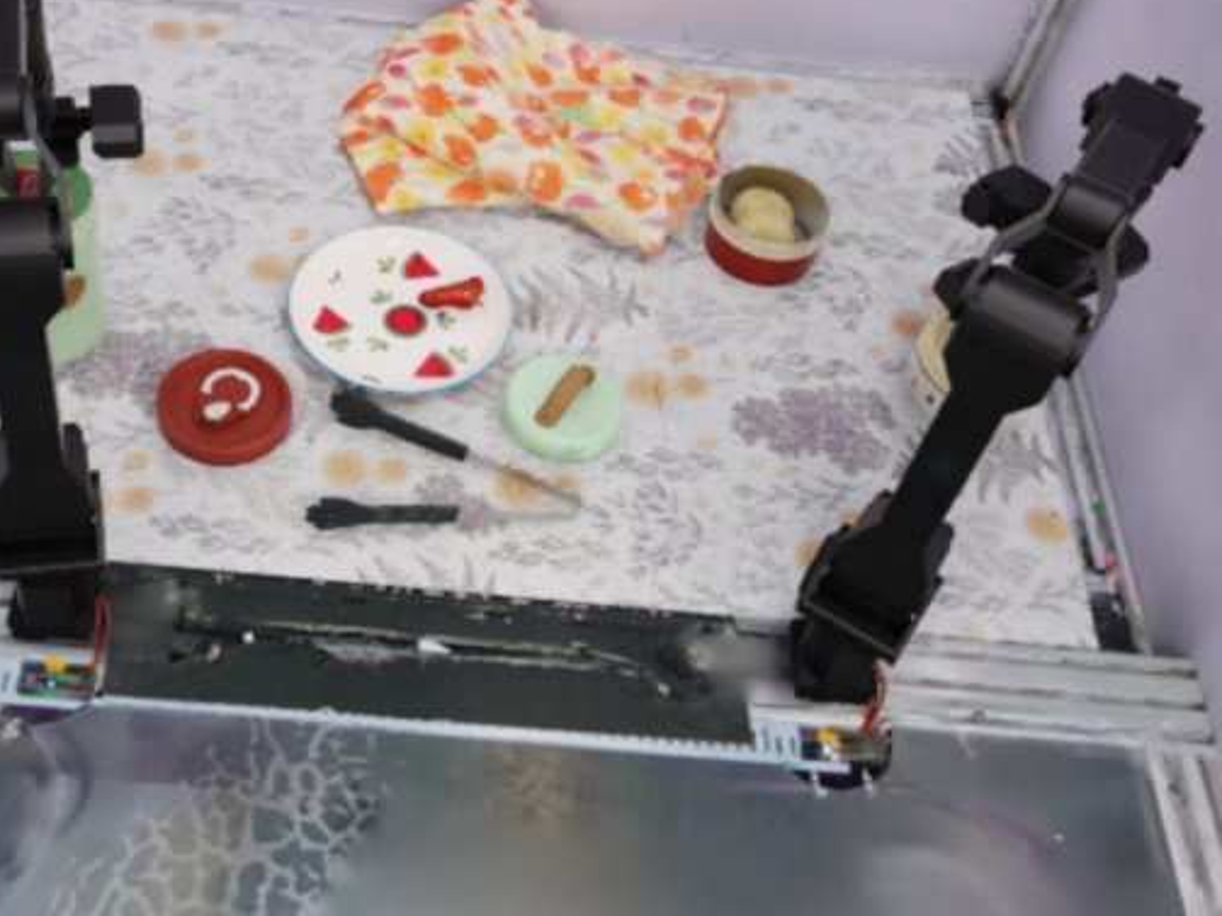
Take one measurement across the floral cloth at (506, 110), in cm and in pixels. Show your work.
Actual size ≈ 36.6 cm
Opposite edges: (359, 88), (716, 143)
Size in pixels = √((716 - 359)² + (143 - 88)²) = 361 px
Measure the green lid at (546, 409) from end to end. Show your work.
Actual size ≈ 11.0 cm
Opposite edges: (498, 409), (623, 409)
Size in pixels = 623 - 498 = 125 px
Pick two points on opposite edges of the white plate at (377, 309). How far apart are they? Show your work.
Actual size ≈ 20.5 cm
Opposite edges: (287, 311), (512, 311)
Size in pixels = 512 - 287 = 225 px
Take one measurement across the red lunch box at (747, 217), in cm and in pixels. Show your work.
Actual size ≈ 11.7 cm
Opposite edges: (709, 198), (818, 252)
Size in pixels = √((818 - 709)² + (252 - 198)²) = 122 px
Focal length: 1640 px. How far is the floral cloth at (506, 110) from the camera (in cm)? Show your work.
Depth = focal length · actual size / size in pixels = 1640 · 36.6 / 361 = 166.3 cm
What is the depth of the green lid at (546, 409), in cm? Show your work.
Depth = focal length · actual size / size in pixels = 1640 · 11.0 / 125 = 144.3 cm
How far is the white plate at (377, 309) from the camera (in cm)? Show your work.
Depth = focal length · actual size / size in pixels = 1640 · 20.5 / 225 = 149.4 cm
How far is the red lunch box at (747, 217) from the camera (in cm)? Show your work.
Depth = focal length · actual size / size in pixels = 1640 · 11.7 / 122 = 157.3 cm
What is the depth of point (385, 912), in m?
1.15
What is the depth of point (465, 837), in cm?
119.3
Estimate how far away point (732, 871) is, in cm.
119.7
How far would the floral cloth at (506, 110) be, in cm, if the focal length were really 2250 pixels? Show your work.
Depth = focal length · actual size / size in pixels = 2250 · 36.6 / 361 = 228.1 cm
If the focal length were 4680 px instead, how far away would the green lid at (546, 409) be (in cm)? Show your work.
Depth = focal length · actual size / size in pixels = 4680 · 11.0 / 125 = 411.8 cm
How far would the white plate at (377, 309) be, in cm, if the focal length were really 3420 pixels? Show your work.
Depth = focal length · actual size / size in pixels = 3420 · 20.5 / 225 = 311.6 cm
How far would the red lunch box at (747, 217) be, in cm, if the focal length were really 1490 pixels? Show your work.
Depth = focal length · actual size / size in pixels = 1490 · 11.7 / 122 = 142.9 cm
